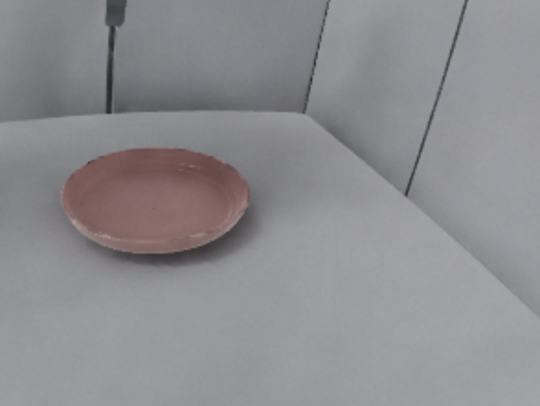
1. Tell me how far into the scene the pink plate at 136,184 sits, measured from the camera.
Estimated at 448 mm.
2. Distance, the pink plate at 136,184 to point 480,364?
roughly 390 mm
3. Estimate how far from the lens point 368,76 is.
Roughly 617 mm.
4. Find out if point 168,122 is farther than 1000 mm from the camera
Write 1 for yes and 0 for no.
0
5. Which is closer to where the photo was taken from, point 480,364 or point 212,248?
The closer one is point 480,364.
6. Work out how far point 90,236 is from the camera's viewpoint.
Estimated at 334 mm.
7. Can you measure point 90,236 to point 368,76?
I get 478 mm.
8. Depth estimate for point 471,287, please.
About 370 mm.
